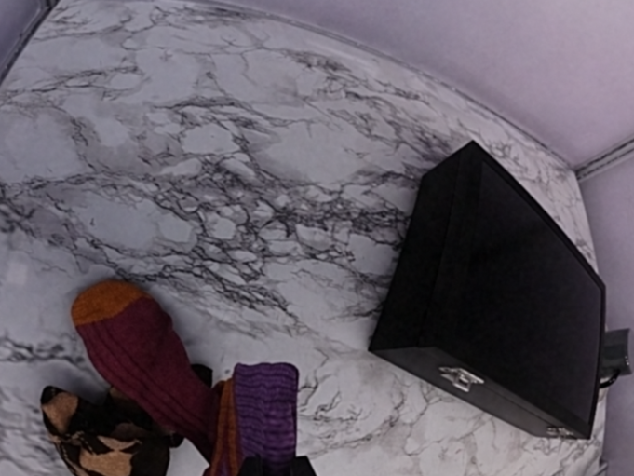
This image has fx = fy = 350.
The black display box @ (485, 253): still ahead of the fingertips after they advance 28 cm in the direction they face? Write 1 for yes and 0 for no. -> 0
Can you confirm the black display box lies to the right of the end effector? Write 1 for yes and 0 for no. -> 1
